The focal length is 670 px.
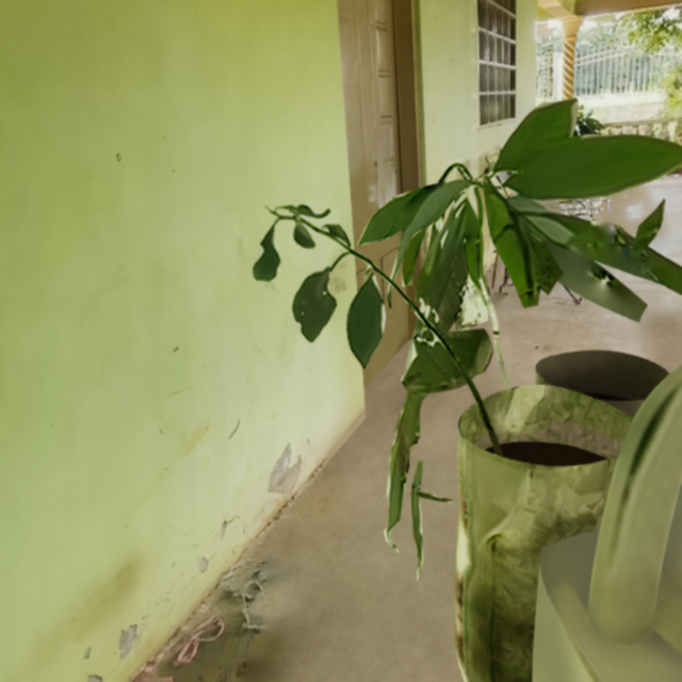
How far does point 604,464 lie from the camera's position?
323mm

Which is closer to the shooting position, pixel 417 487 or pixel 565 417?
pixel 565 417

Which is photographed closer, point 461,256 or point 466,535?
point 466,535

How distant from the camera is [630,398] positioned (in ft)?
1.694

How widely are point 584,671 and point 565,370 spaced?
306 millimetres

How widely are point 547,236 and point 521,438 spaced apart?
0.138 meters

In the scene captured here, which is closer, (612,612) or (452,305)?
(612,612)

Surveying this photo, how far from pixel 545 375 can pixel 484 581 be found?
0.653ft

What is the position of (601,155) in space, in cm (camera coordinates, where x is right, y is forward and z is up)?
(16.8, 43.3, 12.0)

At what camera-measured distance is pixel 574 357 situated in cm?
52.3

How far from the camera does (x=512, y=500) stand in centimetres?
33.8

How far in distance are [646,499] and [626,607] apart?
0.142 ft

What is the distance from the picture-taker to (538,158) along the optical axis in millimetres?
472

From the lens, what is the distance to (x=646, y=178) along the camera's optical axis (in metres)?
0.402

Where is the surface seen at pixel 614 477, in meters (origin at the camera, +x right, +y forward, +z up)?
(0.101, 0.248, -0.051)

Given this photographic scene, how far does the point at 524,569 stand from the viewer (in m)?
0.346

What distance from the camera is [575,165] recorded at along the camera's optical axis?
447 millimetres
